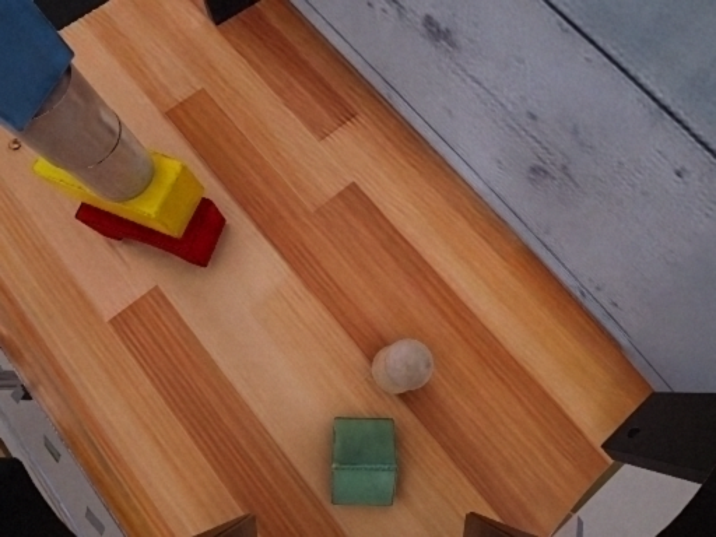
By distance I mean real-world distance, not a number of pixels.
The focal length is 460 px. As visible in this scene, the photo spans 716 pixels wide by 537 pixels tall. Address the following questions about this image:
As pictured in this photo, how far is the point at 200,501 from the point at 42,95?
0.183 m

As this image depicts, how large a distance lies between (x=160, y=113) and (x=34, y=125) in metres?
0.143

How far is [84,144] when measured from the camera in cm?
15.3

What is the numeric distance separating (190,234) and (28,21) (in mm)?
110

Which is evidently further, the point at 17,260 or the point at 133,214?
the point at 17,260

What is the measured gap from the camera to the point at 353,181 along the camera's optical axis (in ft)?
0.858

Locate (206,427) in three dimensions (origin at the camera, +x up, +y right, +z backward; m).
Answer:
(-0.079, -0.075, -0.226)

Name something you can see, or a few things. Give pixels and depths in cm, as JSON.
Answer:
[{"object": "yellow block", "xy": [151, 207], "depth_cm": 19.2}, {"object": "plain wooden cylinder", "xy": [122, 169], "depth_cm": 17.5}, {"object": "red arch block", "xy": [203, 234], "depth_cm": 22.7}, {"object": "plain wooden toy", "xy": [407, 365], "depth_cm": 17.7}, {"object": "green triangular block", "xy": [361, 470], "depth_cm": 20.5}]

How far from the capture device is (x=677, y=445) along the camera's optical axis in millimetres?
184

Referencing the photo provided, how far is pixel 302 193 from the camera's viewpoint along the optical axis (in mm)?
259

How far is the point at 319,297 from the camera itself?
0.244 m

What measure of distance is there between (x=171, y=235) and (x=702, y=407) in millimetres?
248

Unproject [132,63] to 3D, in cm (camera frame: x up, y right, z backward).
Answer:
(12.5, -13.8, -27.8)

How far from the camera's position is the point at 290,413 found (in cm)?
22.9

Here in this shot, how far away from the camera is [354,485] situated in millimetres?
211

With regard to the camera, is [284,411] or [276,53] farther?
[276,53]

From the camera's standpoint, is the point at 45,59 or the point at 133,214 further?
the point at 133,214

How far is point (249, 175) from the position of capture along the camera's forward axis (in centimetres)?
26.1
